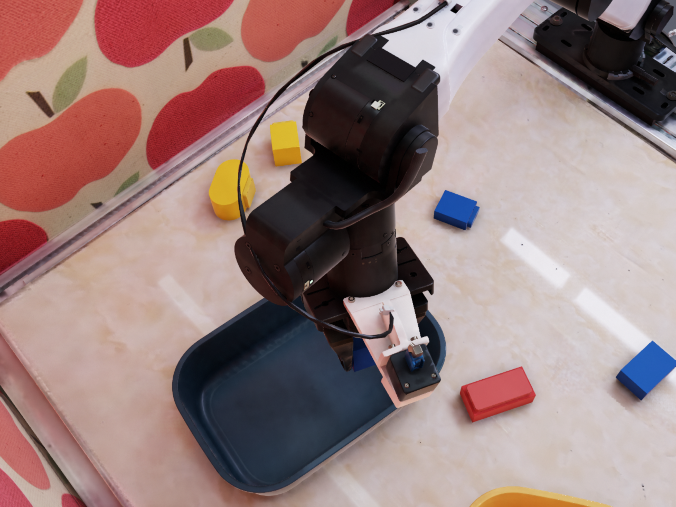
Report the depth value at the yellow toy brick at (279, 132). 900 millimetres from the camera.
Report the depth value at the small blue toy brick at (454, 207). 854 millimetres from the camera.
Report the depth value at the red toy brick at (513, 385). 737 millimetres from the camera.
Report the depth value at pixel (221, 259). 853 millimetres from the camera.
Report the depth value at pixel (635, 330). 787 millimetres from the camera.
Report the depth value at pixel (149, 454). 744 millimetres from the camera.
